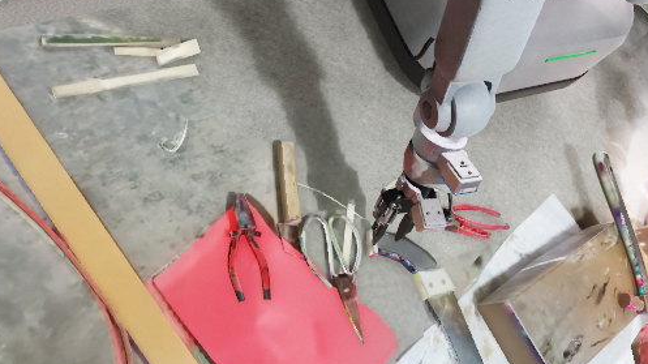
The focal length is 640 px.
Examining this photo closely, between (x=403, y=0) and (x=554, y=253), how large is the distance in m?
0.59

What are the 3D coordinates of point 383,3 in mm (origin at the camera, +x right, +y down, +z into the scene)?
(124, -368, 1303)

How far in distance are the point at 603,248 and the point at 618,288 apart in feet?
0.28

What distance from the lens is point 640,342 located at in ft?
4.27

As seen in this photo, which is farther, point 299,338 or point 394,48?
point 394,48

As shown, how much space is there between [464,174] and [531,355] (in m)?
0.43

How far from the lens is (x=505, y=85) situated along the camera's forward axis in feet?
4.25

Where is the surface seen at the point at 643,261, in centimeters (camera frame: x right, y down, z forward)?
(64.2, 16.0, 127.1)

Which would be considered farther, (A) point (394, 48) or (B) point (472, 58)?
(A) point (394, 48)

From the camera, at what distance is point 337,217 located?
1152mm

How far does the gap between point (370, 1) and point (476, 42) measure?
2.056 ft

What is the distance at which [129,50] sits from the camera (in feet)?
3.70

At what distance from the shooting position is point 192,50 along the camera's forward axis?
1.18 meters

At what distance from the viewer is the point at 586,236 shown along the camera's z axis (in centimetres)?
132.3

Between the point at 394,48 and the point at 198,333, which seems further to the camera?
the point at 394,48

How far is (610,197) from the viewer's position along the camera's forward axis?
52.34 inches

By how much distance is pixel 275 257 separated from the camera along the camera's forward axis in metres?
1.08
